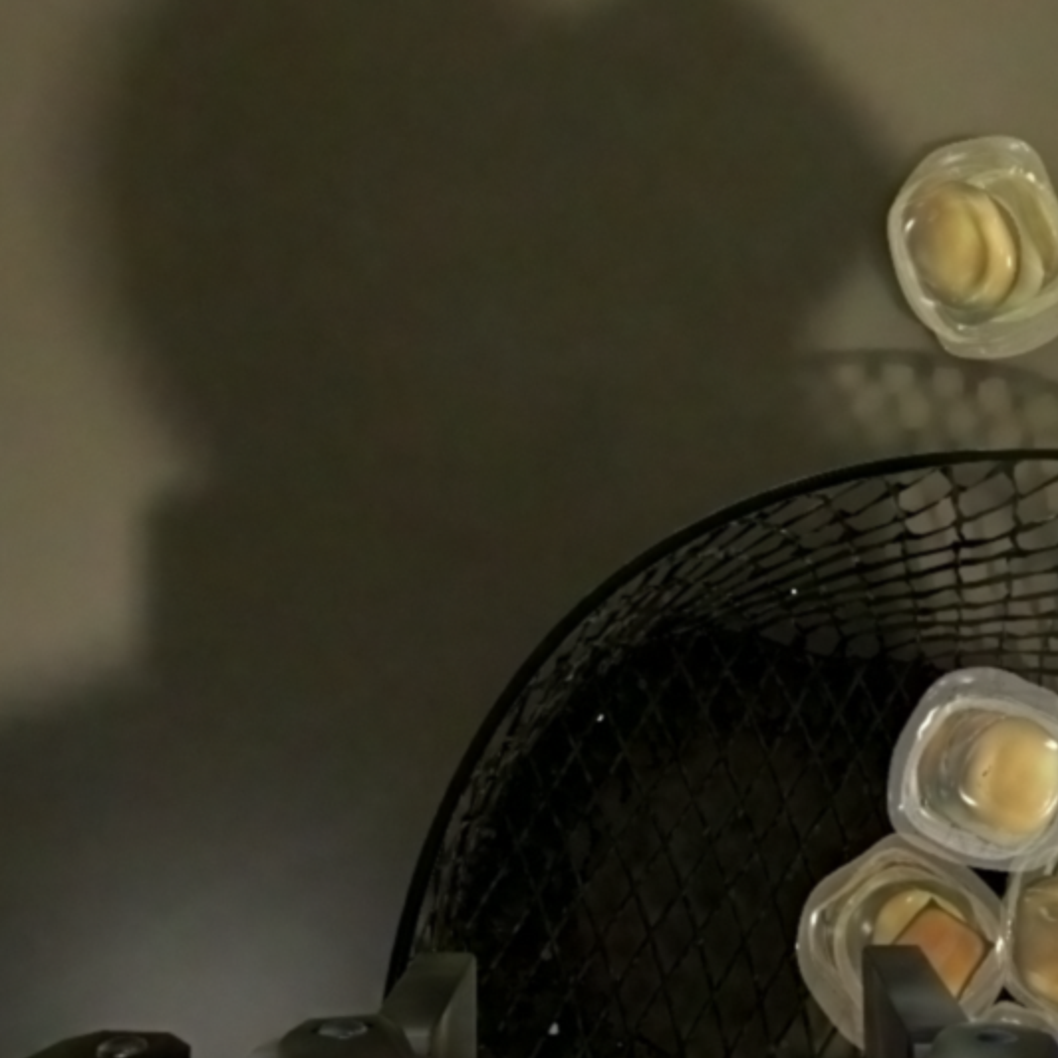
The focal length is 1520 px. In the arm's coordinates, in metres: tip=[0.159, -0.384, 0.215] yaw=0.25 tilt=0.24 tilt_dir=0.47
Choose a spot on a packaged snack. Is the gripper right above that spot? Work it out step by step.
Packaged snack: at (1011, 237)
Where the gripper would land: (528, 877)
Error right in the picture ≈ 0.096 m
Error up in the picture ≈ 0.133 m
Picture right, in the arm's axes = (cos(yaw), sin(yaw)) = (cos(0.25), sin(0.25)) = (0.969, 0.247)
Picture up, in the arm's axes = (-sin(yaw), cos(yaw)) = (-0.247, 0.969)
Move = error right · picture right + error up · picture up = 0.096 · (0.969, 0.247) + 0.133 · (-0.247, 0.969) = (0.060, 0.153) m
New position = tip + move = (0.159, -0.384) + (0.060, 0.153) = (0.219, -0.231) m
Length of the move = √(0.060² + 0.153²) = 0.164 m
Lined up (within 0.02 m)? 0.164 ≥ 0.02, so no
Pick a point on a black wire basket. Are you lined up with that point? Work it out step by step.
Black wire basket: at (679, 638)
Where the gripper would land: (528, 877)
Error right in the picture ≈ 0.033 m
Error up in the picture ≈ 0.049 m
Picture right, in the arm's axes = (cos(yaw), sin(yaw)) = (cos(0.25), sin(0.25)) = (0.969, 0.247)
Picture up, in the arm's axes = (-sin(yaw), cos(yaw)) = (-0.247, 0.969)
Move = error right · picture right + error up · picture up = 0.033 · (0.969, 0.247) + 0.049 · (-0.247, 0.969) = (0.020, 0.056) m
New position = tip + move = (0.159, -0.384) + (0.020, 0.056) = (0.179, -0.328) m
Length of the move = √(0.020² + 0.056²) = 0.059 m
Lined up (within 0.02 m)? 0.059 ≥ 0.02, so no
